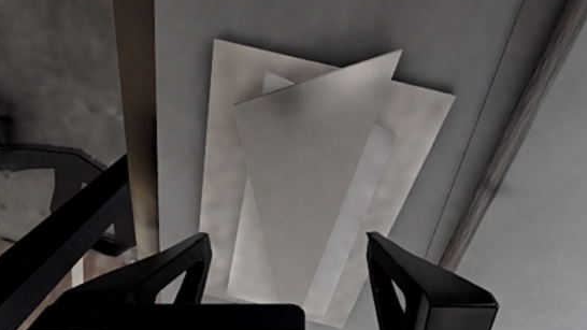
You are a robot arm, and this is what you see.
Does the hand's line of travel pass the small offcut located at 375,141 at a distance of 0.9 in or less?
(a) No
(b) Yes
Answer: a
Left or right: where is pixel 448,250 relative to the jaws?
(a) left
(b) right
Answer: b
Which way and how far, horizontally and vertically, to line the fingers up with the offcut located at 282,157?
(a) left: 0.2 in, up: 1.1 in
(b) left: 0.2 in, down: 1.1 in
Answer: a
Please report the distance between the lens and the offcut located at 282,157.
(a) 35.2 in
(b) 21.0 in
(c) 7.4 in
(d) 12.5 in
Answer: c
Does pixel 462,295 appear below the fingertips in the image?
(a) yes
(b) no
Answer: a
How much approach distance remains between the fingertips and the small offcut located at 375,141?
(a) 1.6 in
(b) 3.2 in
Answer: a
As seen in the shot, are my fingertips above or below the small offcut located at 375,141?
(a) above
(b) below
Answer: b
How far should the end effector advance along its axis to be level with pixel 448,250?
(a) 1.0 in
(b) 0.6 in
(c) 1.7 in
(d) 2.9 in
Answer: c
